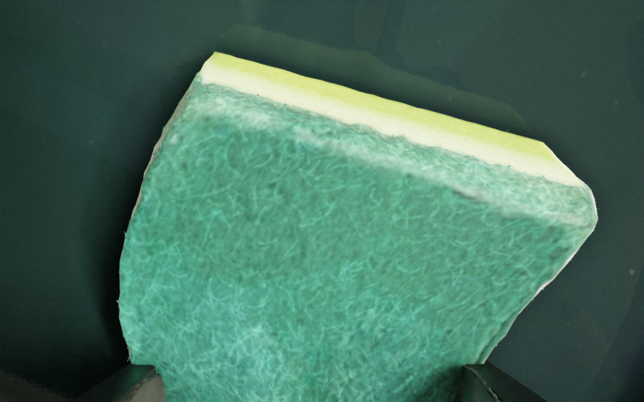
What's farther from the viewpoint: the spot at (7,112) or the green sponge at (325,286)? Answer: It's the spot at (7,112).
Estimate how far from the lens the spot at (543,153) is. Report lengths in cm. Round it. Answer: It's roughly 12 cm from the lens.
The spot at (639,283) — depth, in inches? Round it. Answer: I'd estimate 6 in.
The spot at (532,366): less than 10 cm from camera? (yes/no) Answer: No.
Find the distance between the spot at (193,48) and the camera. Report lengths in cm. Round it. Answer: The camera is 13 cm from the spot at (193,48).
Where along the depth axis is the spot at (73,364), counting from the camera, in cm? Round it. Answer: The depth is 16 cm.
